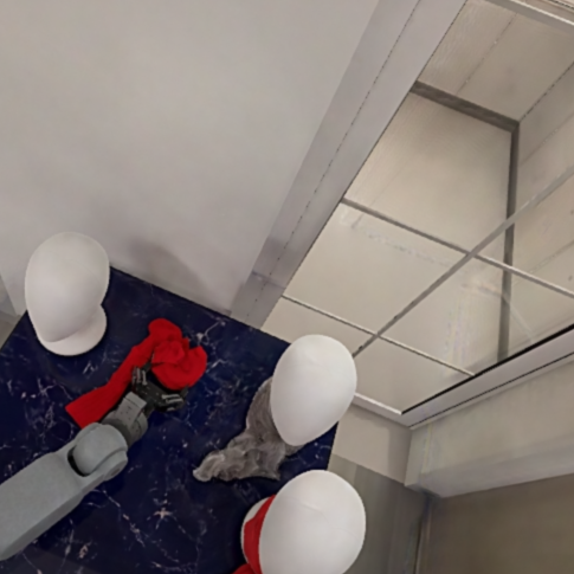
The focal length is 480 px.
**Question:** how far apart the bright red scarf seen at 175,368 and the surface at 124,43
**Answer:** 679 millimetres or so.

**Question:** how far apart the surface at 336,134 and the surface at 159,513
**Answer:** 875 millimetres or so.

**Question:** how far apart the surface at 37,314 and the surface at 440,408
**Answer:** 1513 millimetres or so.

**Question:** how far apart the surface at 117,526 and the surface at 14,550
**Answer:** 254 millimetres or so.

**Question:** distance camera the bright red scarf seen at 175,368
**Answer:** I'd estimate 1093 millimetres.

